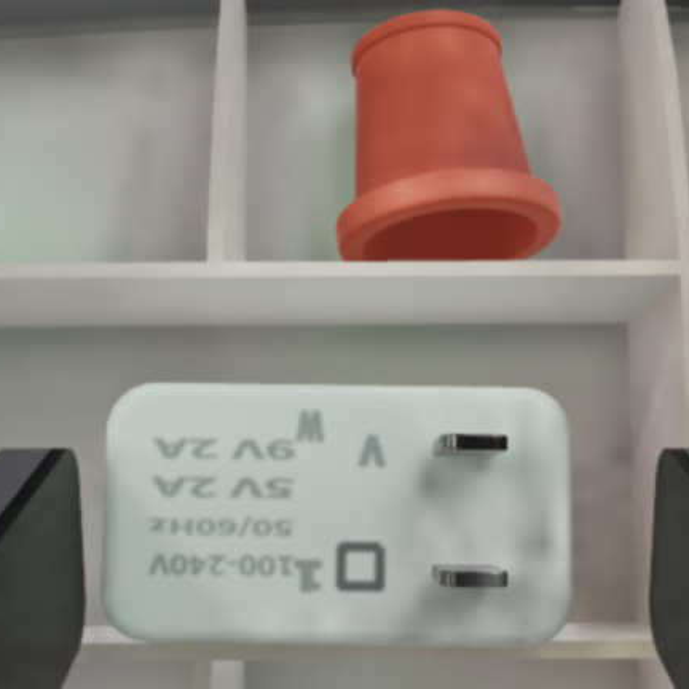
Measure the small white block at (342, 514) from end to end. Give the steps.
Actual size ≈ 4.9 cm
Opposite edges: (104, 511), (572, 518)
Size in pixels = sqrt((572 - 104)^2 + (518 - 511)^2) = 468 px
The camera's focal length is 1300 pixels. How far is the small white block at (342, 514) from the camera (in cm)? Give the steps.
Depth = focal length * actual size / size in pixels = 1300 * 4.9 / 468 = 13.6 cm
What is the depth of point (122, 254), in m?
0.19
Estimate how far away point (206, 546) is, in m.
0.13
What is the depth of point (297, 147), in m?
0.19
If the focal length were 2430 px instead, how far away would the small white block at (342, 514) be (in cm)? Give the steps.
Depth = focal length * actual size / size in pixels = 2430 * 4.9 / 468 = 25.4 cm
